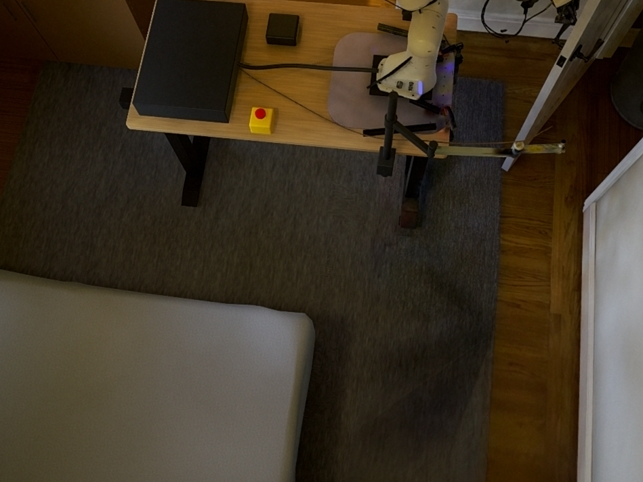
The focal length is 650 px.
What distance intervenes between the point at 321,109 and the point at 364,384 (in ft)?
4.012

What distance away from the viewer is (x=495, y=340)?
2.912m

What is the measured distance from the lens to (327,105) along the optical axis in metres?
2.453

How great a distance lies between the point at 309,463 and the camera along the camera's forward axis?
9.080ft

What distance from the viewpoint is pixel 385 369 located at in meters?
2.883

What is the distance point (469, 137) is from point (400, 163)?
372 millimetres

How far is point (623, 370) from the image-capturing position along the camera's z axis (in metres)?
2.415

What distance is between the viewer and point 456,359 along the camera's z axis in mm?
2886

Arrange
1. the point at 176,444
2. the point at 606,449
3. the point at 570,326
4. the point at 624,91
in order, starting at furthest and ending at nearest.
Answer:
1. the point at 624,91
2. the point at 570,326
3. the point at 606,449
4. the point at 176,444

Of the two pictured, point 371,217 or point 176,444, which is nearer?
point 176,444

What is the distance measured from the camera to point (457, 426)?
279.3 centimetres

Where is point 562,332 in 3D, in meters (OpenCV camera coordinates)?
(1.081, 0.413, 2.912)

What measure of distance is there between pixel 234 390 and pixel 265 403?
0.409ft

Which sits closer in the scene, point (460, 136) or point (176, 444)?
point (176, 444)

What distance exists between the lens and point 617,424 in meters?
2.408

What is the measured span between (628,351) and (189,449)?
163.8 centimetres

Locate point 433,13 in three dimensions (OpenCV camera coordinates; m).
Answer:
(0.358, -0.725, 2.072)
